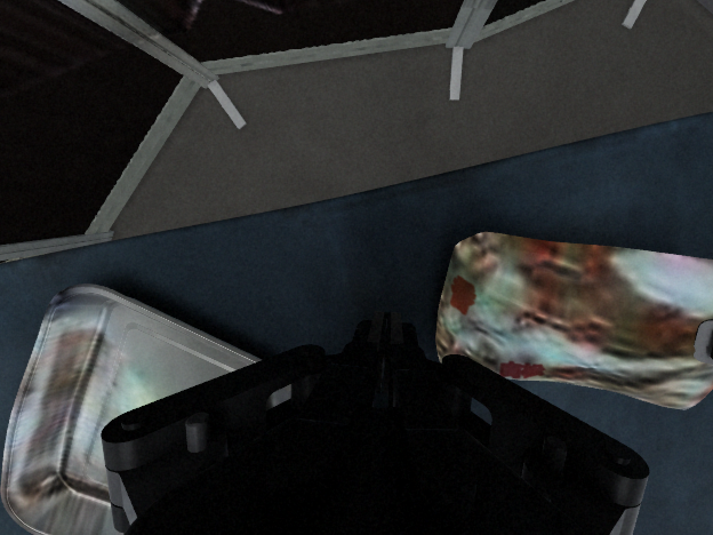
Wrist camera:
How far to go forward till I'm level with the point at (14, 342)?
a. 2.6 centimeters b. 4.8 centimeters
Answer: b.
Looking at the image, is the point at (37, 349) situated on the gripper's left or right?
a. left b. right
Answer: a.
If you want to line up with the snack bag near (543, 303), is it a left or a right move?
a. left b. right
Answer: b.
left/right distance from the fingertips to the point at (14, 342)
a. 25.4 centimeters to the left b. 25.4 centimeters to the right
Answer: a.
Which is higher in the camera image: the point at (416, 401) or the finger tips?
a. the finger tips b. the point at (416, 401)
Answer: a.
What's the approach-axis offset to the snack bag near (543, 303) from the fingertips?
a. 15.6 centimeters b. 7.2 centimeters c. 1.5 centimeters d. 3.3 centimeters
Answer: c.
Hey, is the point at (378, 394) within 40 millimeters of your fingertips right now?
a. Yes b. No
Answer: b.
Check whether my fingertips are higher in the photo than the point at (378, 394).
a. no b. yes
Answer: b.
